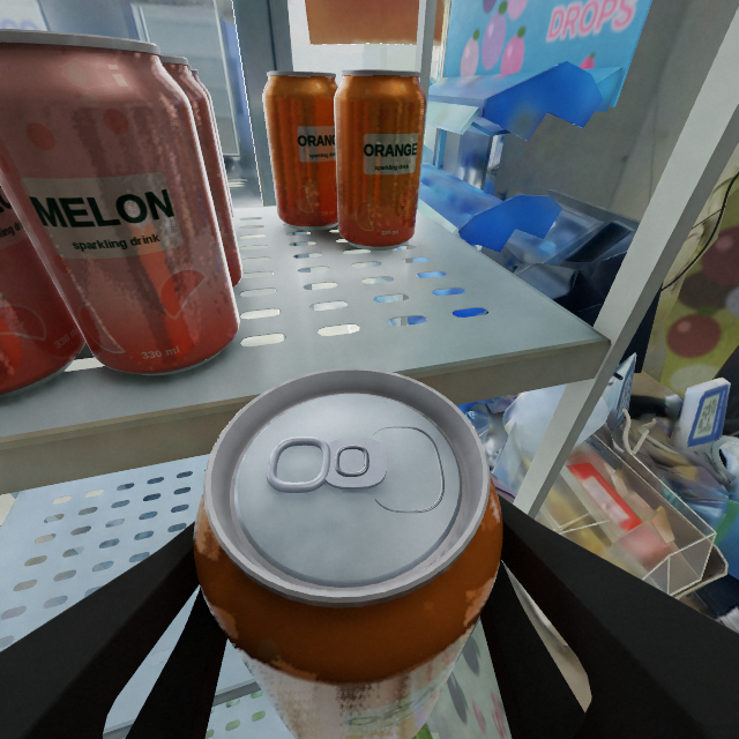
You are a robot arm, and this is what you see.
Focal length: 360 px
Prompt: Looking at the wrist camera feed, what's the up/down separation between the clear tray at column 698, row 545 and the gripper's pointing line? (in metres) Leave out the unit. Count up as positive.
Response: -0.194

Prompt: Looking at the wrist camera feed, what's the up/down separation between the pink can at column 110, row 240 and the gripper's pointing line? (in metres) Leave out the unit. Use signs: + is up.
Response: 0.071

Prompt: How far should you strafe to line up with the pink can at column 110, row 240? (in metres) Leave out the unit. Use signs: + is left.
Response: 0.078

